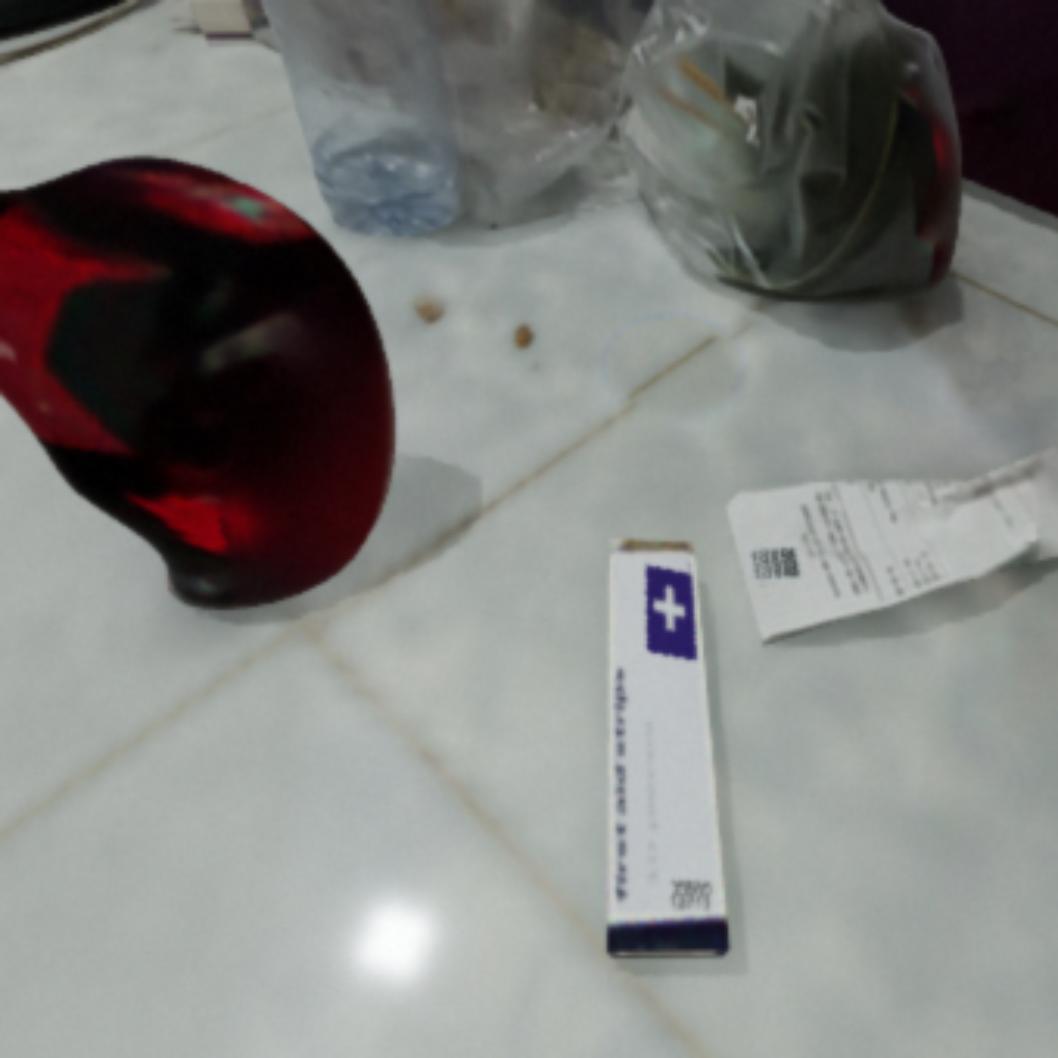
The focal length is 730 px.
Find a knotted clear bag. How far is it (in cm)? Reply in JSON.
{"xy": [866, 191], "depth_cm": 32.1}
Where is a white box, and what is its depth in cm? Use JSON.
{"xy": [645, 885], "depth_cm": 21.4}
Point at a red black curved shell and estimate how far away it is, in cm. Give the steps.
Position in the image: (104, 294)
Endpoints: (37, 439), (289, 208)
Span in the image = sqrt((289 - 37)**2 + (439 - 208)**2) = 342 px
Physical span ~ 10.5 cm
Depth = focal length * physical span / span in the image = 730 * 10.5 / 342 = 22.4 cm
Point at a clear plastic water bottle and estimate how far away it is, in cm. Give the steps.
Position in the image: (378, 147)
Endpoints: (298, 129), (454, 84)
Span in the image = sqrt((454 - 298)**2 + (129 - 84)**2) = 162 px
Physical span ~ 9.0 cm
Depth = focal length * physical span / span in the image = 730 * 9.0 / 162 = 40.6 cm
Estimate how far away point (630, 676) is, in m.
0.25
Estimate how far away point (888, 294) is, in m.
0.40
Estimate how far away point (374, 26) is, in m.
0.36
